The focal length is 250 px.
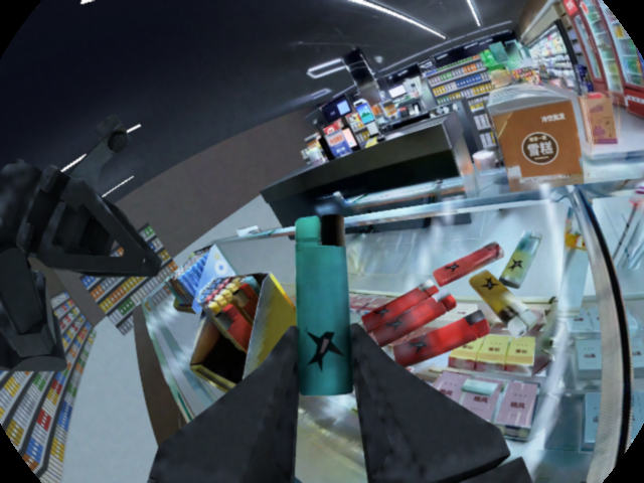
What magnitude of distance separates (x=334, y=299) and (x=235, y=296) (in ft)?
0.583

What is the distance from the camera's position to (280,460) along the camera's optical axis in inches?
2.57

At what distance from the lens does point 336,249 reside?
0.112m

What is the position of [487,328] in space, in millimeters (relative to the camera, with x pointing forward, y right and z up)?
(158, 126, -66)

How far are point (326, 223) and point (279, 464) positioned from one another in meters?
0.101

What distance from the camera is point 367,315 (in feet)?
0.794

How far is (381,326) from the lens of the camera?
0.721 feet

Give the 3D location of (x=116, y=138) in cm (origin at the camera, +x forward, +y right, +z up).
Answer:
(15.8, -17.9, 8.9)

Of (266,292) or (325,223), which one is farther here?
(266,292)

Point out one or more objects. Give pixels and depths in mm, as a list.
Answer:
- yellow lighter (506,308): 160 mm
- red lighter (410,296): 235 mm
- teal lighter (328,293): 105 mm

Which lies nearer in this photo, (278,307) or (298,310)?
(298,310)

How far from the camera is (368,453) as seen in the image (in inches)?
2.62

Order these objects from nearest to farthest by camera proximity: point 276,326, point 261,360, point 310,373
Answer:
point 310,373 < point 261,360 < point 276,326

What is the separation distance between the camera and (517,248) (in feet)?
0.666

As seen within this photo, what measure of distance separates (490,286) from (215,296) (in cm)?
28.6

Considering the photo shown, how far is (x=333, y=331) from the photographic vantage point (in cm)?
10.0

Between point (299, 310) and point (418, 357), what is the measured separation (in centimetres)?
12.4

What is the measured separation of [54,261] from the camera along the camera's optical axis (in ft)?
0.338
